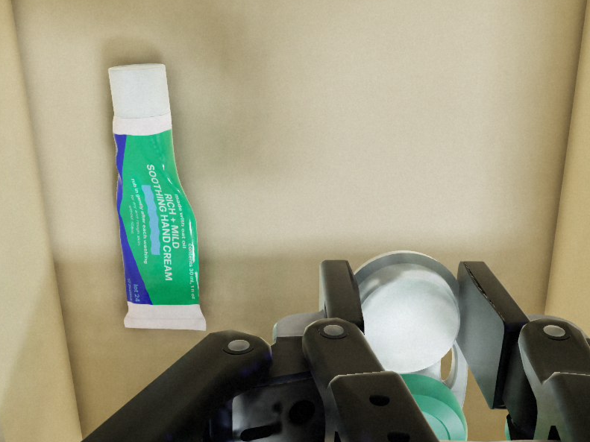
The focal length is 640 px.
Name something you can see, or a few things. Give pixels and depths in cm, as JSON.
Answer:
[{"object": "green tube", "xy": [151, 165], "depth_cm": 25.6}]

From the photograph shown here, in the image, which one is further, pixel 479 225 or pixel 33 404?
pixel 479 225

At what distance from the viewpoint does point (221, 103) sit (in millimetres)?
270

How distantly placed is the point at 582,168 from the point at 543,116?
2.8 cm

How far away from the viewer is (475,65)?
0.27 m

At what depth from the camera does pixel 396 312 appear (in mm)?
163

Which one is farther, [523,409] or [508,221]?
[508,221]

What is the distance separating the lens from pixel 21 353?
0.25m

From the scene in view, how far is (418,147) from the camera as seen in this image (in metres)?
0.28

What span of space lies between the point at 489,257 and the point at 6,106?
0.708 feet

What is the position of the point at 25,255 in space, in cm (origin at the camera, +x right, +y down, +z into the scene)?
(-10.9, 1.4, 25.9)

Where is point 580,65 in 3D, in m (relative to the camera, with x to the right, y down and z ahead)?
(0.118, -0.064, 0.268)

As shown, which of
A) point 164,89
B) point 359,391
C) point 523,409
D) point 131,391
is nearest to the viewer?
point 359,391

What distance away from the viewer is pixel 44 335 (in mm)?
277

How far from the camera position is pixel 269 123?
27.3 centimetres

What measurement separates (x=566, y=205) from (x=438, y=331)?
149mm

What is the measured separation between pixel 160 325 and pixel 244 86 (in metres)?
0.11

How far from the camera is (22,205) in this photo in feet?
0.85
